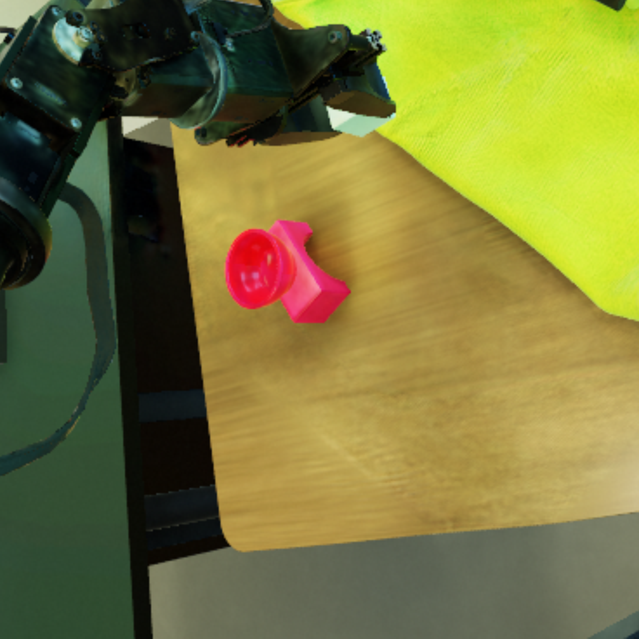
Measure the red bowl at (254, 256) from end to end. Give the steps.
Physical span ≈ 4.5 cm
Edges: (261, 229), (261, 307)
Apparent span = 307 - 229 = 78 px
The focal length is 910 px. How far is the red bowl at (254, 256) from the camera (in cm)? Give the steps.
Depth = focal length · physical span / apparent span = 910 · 4.5 / 78 = 52.5 cm
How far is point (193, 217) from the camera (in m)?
0.659
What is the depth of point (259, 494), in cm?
58.5
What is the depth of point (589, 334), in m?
0.445
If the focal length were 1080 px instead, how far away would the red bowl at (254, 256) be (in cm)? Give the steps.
Depth = focal length · physical span / apparent span = 1080 · 4.5 / 78 = 62.3 cm
